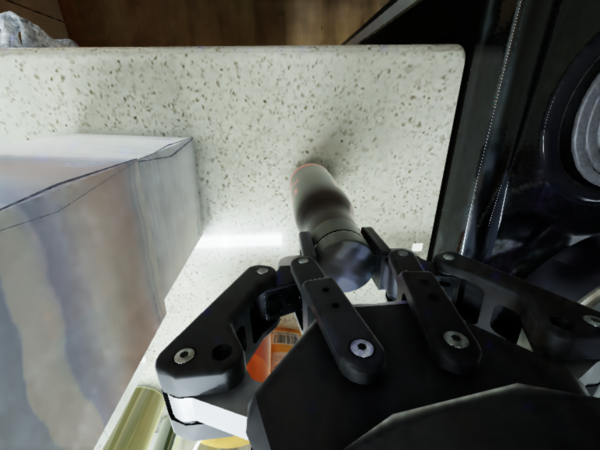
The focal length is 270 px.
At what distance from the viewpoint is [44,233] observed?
92mm

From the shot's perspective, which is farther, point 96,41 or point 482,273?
point 96,41

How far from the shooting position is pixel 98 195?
0.12m

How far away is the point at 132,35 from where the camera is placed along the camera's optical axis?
93.4cm

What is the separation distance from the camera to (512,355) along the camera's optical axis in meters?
0.07

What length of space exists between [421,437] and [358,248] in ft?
0.35

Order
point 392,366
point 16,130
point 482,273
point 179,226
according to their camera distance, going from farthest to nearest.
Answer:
point 16,130, point 179,226, point 482,273, point 392,366

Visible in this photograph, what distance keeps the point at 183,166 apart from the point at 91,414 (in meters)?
0.19

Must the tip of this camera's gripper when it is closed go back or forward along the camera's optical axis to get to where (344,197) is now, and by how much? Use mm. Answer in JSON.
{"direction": "forward", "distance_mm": 26}

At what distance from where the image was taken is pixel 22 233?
0.278ft

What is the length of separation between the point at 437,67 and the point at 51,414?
1.145 feet

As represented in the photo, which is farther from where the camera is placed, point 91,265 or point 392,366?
point 91,265

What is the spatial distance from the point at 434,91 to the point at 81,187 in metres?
0.30

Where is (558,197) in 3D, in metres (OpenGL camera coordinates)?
(0.260, 0.028, -0.277)

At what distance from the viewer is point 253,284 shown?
0.11 m

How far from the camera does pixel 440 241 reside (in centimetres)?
32.2

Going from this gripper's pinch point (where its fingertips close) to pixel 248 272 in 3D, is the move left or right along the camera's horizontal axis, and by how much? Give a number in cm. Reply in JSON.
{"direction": "left", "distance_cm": 4.3}

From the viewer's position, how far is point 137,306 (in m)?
0.15

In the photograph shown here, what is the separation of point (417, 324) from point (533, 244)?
30.6 cm

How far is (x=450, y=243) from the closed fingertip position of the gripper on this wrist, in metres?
0.19

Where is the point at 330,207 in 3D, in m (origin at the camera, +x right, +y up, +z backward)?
(0.020, 0.011, -0.178)

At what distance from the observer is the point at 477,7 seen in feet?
0.81

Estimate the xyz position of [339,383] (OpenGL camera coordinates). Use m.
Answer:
(0.010, -0.039, -0.067)

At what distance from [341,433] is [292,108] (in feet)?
0.86

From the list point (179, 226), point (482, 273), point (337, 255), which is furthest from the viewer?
point (179, 226)

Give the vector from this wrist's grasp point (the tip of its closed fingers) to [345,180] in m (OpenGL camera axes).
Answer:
(0.028, 0.060, -0.130)

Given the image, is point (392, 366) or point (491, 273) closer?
point (392, 366)
